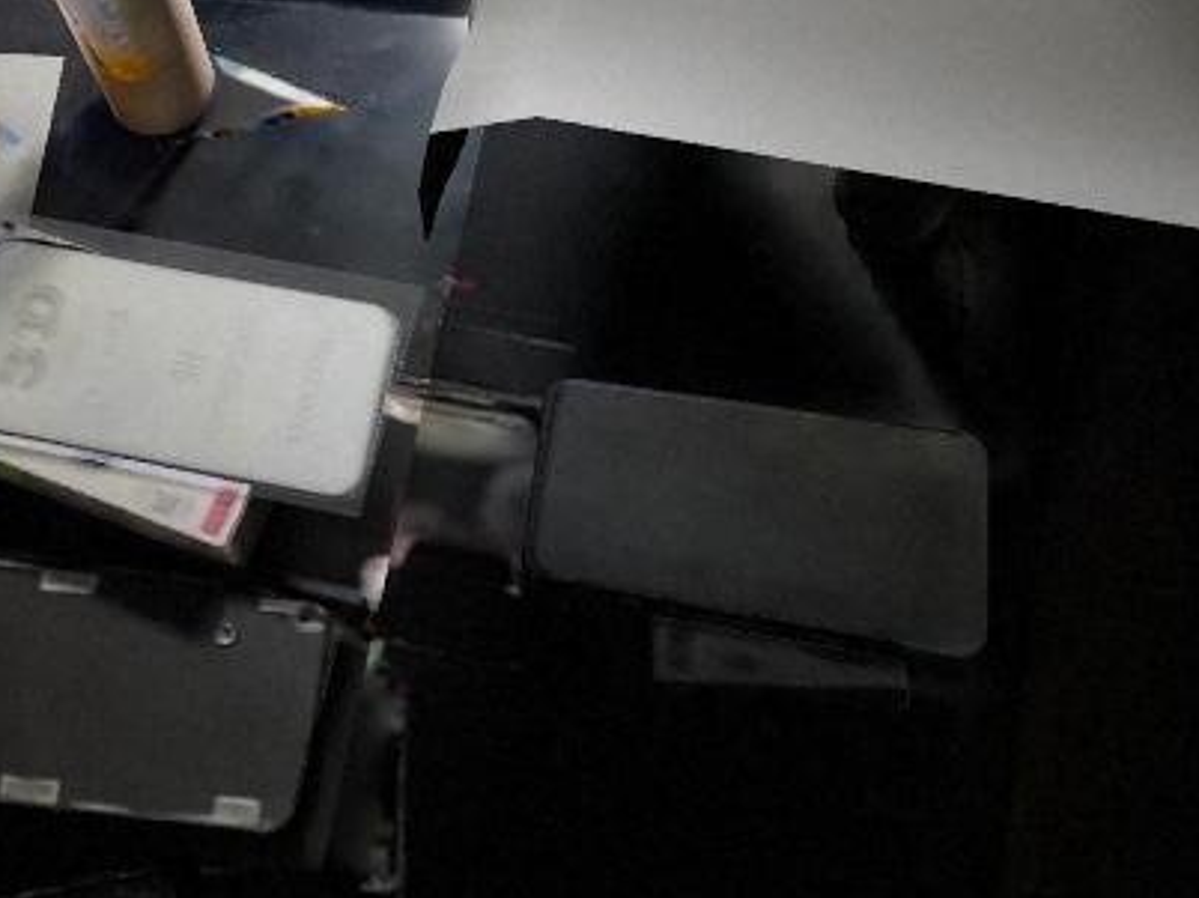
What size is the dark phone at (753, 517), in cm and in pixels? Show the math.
Physical size ≈ 14.2 cm
Opposite edges: (530, 487), (986, 550)
Size in pixels = √((986 - 530)² + (550 - 487)²) = 460 px
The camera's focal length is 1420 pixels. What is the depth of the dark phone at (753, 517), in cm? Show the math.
Distance from the camera = focal length × physical size / size in pixels = 1420 × 14.2 / 460 = 43.8 cm
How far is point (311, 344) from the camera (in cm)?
45.0
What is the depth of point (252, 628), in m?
0.440
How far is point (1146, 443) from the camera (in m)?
0.372
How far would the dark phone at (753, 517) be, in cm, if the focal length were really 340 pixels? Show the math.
Distance from the camera = focal length × physical size / size in pixels = 340 × 14.2 / 460 = 10.5 cm
